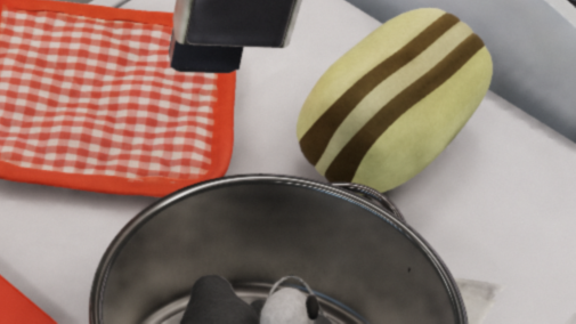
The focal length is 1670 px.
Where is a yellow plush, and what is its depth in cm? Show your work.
Location: (421, 90)
Edge pixels: (321, 174), (468, 26)
Size in the image = √((468 − 321)² + (174 − 26)²) = 209 px
Real size ≈ 8.4 cm
Depth = focal length × real size / size in the image = 1670 × 8.4 / 209 = 67.1 cm
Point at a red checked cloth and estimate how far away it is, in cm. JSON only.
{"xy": [57, 120], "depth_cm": 66.0}
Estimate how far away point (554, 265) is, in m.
0.64
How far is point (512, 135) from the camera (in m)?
0.69
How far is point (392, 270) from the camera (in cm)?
58.2
